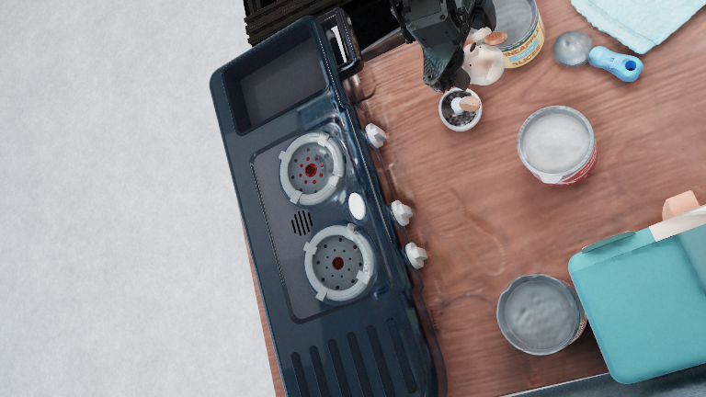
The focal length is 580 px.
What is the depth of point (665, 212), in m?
0.45
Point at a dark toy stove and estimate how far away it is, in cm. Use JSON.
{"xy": [347, 332], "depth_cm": 60.0}
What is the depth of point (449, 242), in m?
0.61
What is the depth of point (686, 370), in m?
0.49
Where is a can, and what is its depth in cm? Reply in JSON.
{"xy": [541, 327], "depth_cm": 48.9}
